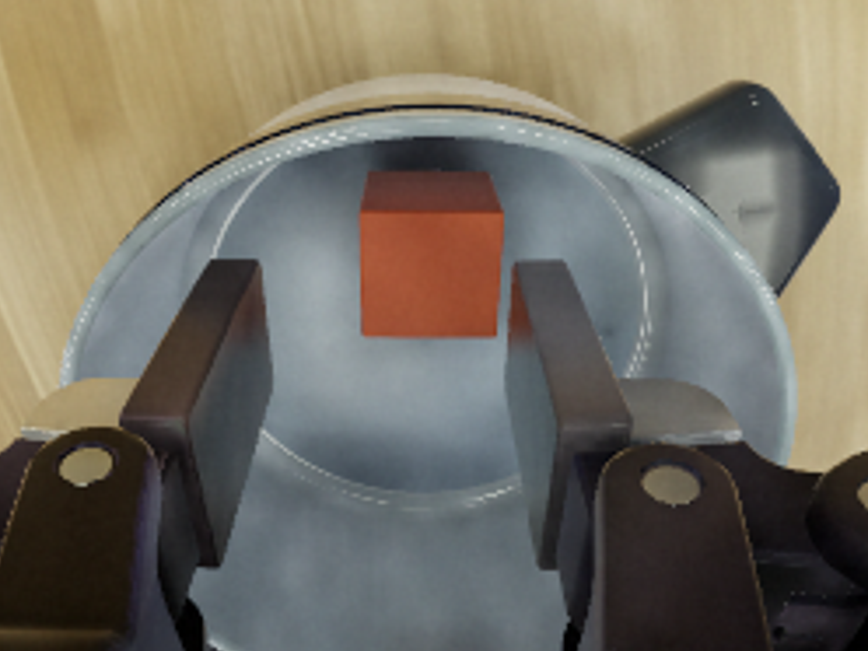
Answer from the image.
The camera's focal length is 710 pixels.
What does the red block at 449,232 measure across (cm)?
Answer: 2.5
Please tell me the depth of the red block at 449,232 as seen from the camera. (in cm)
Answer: 12.5
